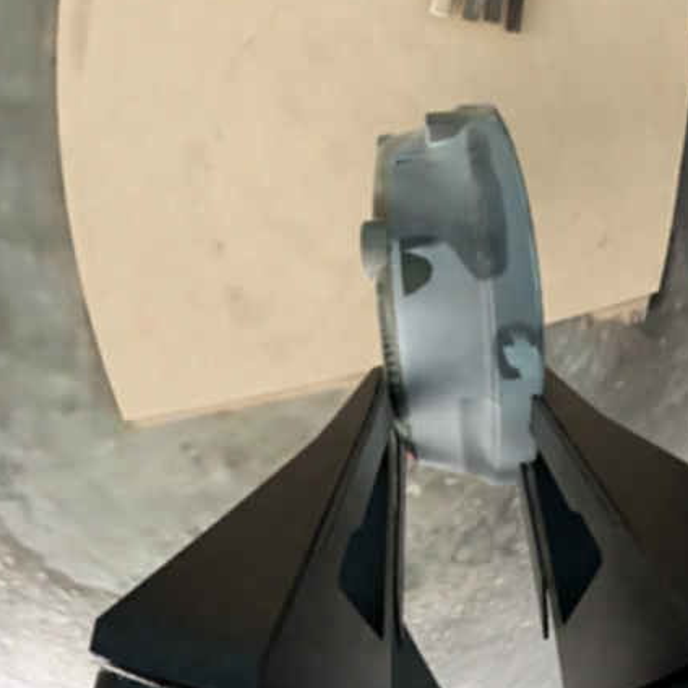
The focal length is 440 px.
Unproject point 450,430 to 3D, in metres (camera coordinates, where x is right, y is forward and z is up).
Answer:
(0.021, 0.088, -0.018)

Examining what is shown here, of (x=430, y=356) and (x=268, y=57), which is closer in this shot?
(x=430, y=356)

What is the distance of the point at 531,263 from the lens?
70 millimetres

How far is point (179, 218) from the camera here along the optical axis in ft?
0.51

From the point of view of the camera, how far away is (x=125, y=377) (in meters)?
0.18

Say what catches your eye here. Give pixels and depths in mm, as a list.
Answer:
- silver round housing cover (456, 289): 76 mm

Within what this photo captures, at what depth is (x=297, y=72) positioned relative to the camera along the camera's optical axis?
0.461 feet

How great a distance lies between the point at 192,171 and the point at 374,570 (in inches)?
5.49

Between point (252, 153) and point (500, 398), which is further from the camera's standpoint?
point (252, 153)

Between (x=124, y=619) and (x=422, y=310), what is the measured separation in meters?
0.07

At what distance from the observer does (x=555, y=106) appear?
17.2 centimetres

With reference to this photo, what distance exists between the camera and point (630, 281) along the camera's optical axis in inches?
9.61

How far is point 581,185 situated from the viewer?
198mm

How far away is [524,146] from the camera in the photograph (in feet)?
0.59

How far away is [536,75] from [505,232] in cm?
15.0

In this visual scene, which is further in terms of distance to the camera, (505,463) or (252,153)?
(252,153)

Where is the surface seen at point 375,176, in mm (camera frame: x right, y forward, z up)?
(6, 92, 36)

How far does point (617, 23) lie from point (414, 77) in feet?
0.42
